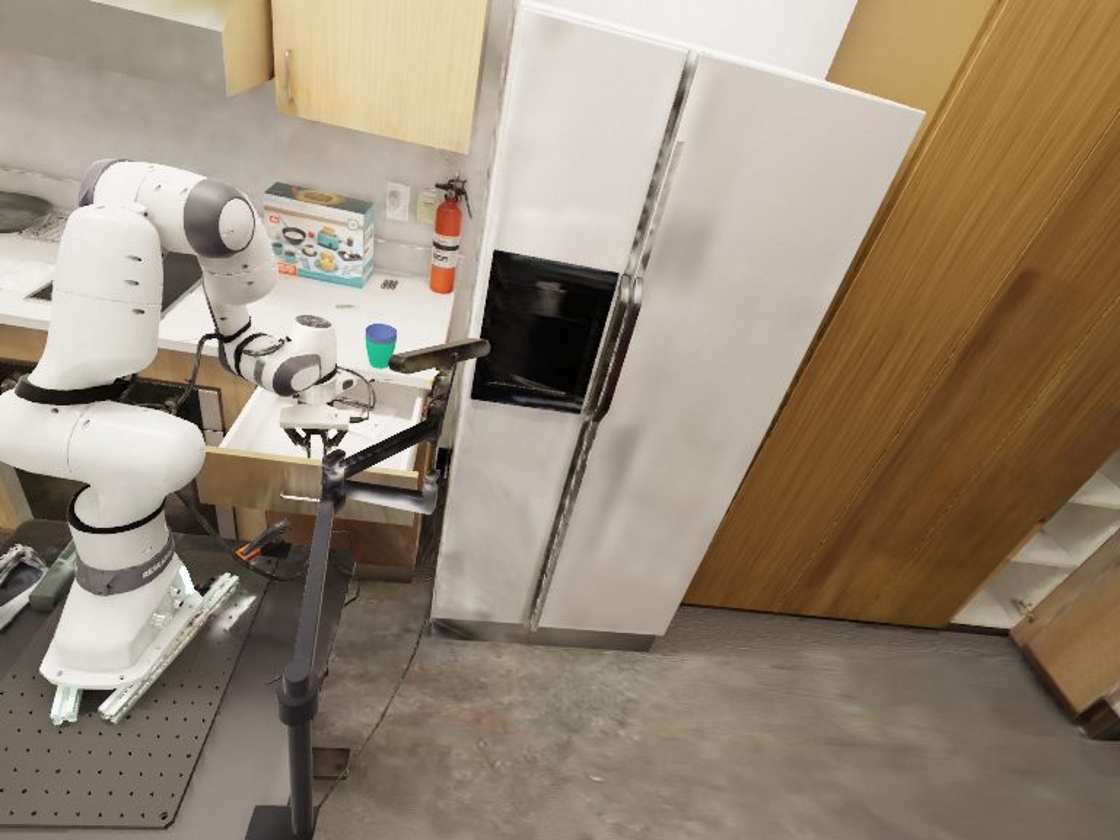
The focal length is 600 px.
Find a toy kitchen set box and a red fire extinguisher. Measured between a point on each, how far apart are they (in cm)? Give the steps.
Toy kitchen set box: at (328, 245), depth ~ 178.4 cm
Red fire extinguisher: at (448, 216), depth ~ 181.6 cm
Difference across the image ~ 36.4 cm
Depth difference = 181.6 - 178.4 = 3.2 cm
Total distance = sqrt(difference across the image**2 + depth difference**2) = sqrt(36.4**2 + 3.2**2) = 36.5 cm
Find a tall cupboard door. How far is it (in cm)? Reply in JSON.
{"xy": [861, 563], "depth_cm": 213.4}
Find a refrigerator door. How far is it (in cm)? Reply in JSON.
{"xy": [509, 503], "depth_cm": 160.2}
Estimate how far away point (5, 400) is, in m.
0.740
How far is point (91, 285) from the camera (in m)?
0.704
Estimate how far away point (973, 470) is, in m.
1.896
